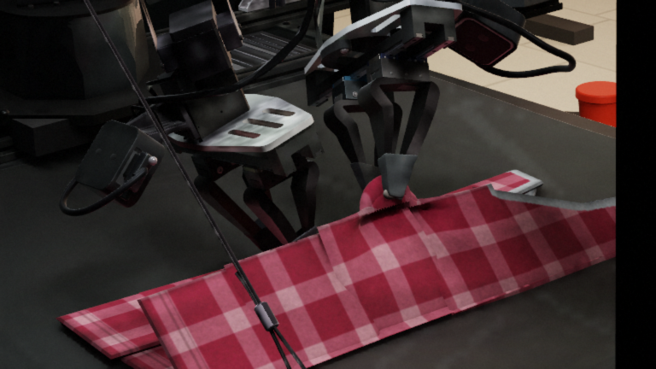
The spot at pixel x=456, y=164 and the folded pink plaid cloth @ x=471, y=225: which of them is farther from the lens? -> spot at pixel x=456, y=164
The spot at pixel x=23, y=8 and the spot at pixel x=563, y=330: which of them is farther from the lens? -> spot at pixel x=23, y=8
Please tell me the depth of the spot at pixel x=389, y=227 as seen from the camera. Answer in meters. Just the number. -> 1.23
Where along the depth axis is the spot at pixel x=331, y=260, counting from the camera? Answer in meters. Just the number. -> 1.19
Find the distance between the spot at pixel x=127, y=147 and the camera. Answer in meters. Just the number. -> 1.18
